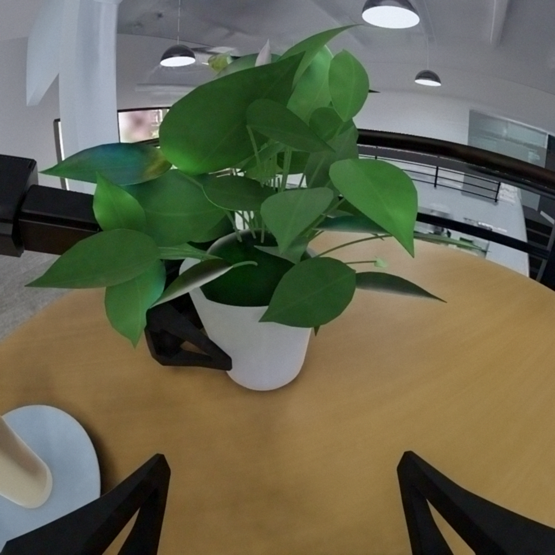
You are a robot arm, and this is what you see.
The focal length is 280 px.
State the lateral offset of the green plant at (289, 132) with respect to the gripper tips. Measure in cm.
right by 0.2 centimeters
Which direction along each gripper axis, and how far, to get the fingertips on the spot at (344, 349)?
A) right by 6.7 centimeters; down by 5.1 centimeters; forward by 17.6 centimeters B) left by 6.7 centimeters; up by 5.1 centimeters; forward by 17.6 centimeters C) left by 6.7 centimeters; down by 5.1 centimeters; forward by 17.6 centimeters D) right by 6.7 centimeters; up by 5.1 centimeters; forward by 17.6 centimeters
A) right by 6.7 centimeters; down by 5.1 centimeters; forward by 17.6 centimeters
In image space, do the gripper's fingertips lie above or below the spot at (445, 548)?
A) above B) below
A) above
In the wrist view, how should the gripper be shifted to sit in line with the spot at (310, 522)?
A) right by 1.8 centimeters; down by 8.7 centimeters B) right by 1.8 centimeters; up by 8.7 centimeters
A) right by 1.8 centimeters; down by 8.7 centimeters
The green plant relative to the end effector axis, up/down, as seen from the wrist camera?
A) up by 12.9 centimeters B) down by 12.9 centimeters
A) up by 12.9 centimeters
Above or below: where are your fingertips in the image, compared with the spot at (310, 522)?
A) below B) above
B) above
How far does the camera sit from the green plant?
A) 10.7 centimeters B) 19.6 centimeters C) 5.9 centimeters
A) 10.7 centimeters
